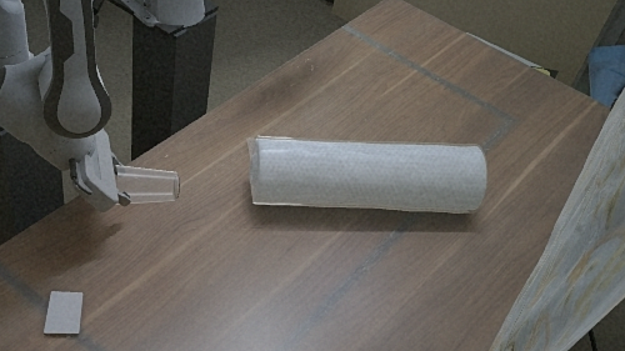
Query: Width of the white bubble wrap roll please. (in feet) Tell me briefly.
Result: About 0.4 feet across.
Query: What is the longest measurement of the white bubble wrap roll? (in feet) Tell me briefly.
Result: Roughly 1.4 feet.
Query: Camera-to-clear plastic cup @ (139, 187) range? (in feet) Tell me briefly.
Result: Close to 4.4 feet.
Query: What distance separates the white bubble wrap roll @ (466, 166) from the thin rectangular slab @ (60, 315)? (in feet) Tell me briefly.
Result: About 2.5 feet.
